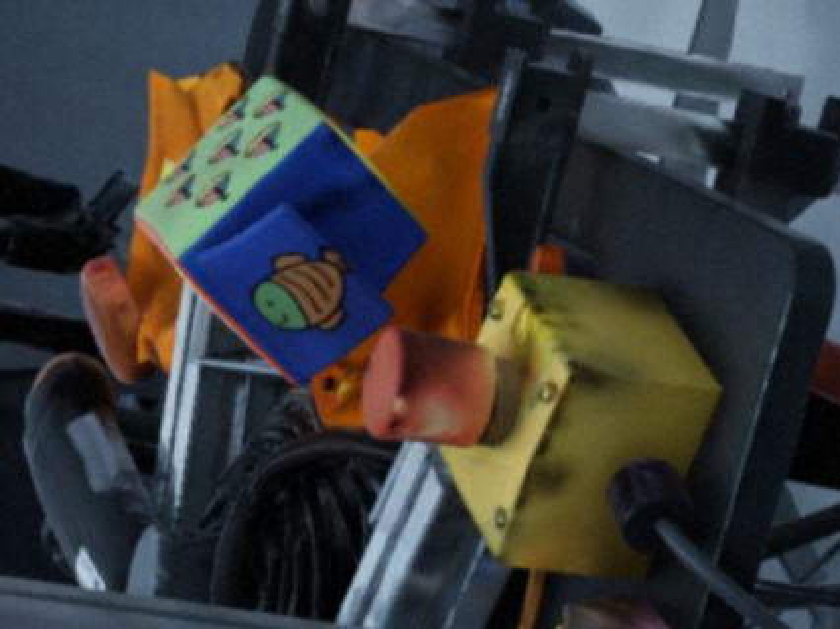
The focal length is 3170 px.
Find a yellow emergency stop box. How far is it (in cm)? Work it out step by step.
Pixel: (598, 411)
Edge pixels: (362, 400), (701, 441)
Size in pixels = √((701 − 362)² + (441 − 400)²) = 341 px
Actual size ≈ 11.2 cm
Depth = focal length × actual size ÷ size in pixels = 3170 × 11.2 ÷ 341 = 104.1 cm
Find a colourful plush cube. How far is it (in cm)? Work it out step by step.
Pixel: (257, 245)
Edge pixels: (213, 310), (365, 158)
Size in pixels = √((365 − 213)² + (310 − 158)²) = 215 px
Actual size ≈ 8.1 cm
Depth = focal length × actual size ÷ size in pixels = 3170 × 8.1 ÷ 215 = 119.4 cm
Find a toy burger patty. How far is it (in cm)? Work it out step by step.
Pixel: (105, 324)
Edge pixels: (94, 258), (136, 384)
Size in pixels = √((136 − 94)² + (384 − 258)²) = 133 px
Actual size ≈ 6.4 cm
Depth = focal length × actual size ÷ size in pixels = 3170 × 6.4 ÷ 133 = 152.5 cm
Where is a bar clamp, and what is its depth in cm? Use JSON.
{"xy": [793, 164], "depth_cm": 116.2}
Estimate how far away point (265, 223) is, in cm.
115.7
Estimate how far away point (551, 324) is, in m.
1.042
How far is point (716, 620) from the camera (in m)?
1.024
